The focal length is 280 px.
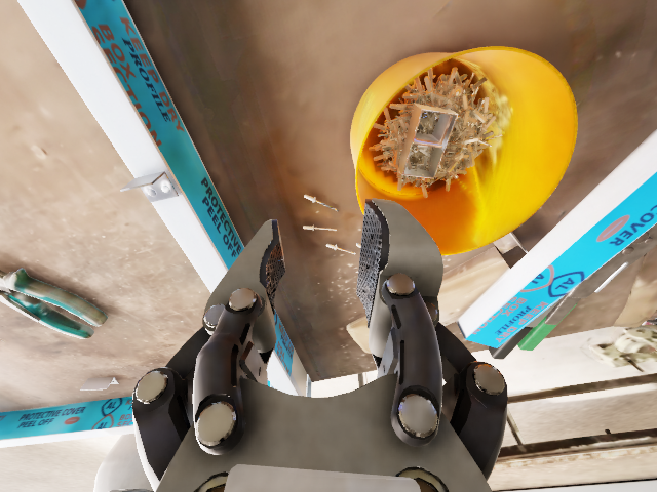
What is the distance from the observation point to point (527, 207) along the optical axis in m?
0.179

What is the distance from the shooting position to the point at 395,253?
8.6 cm

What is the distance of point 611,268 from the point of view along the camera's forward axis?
29.2 cm

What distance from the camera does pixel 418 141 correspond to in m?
0.197

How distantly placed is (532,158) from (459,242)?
6.8cm

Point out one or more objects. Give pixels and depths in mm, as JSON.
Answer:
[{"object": "teal long nose pliers", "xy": [32, 290], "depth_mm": 309}, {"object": "long blue filmed tube", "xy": [540, 272], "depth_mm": 255}, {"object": "rectangular tube offcut", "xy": [413, 120], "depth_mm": 195}, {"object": "rivets", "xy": [448, 86], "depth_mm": 191}]

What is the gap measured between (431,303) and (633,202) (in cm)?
23.8

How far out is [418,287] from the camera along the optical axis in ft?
0.303

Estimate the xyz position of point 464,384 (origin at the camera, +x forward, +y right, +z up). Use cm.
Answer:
(7.7, 3.7, -3.8)

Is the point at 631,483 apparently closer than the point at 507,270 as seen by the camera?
No

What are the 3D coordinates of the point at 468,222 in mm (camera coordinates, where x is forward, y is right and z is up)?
(208, 104, 17)

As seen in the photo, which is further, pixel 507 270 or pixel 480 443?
pixel 507 270

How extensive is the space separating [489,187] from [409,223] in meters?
0.159

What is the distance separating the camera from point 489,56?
146 mm

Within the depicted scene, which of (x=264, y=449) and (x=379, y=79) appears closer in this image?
(x=264, y=449)

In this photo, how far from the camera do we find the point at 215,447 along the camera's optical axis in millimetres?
56

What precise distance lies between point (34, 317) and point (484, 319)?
0.506 metres

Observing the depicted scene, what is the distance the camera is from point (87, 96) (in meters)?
0.166
